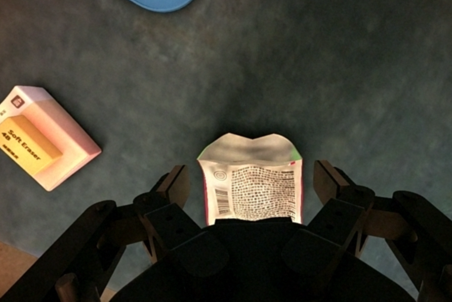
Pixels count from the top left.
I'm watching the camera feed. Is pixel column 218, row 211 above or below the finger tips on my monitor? Below.
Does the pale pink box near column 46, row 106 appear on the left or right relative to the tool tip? left
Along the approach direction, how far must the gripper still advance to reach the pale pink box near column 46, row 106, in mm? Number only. 35
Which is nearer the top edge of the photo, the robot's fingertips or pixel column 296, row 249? The robot's fingertips.
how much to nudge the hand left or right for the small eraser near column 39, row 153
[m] left: 0.164
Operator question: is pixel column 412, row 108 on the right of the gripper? Yes.
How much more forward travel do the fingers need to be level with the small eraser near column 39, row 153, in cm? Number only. 1.6
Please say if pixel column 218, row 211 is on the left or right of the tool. left
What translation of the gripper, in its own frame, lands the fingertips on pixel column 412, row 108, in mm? right: 149 / up: 36 / forward: 61
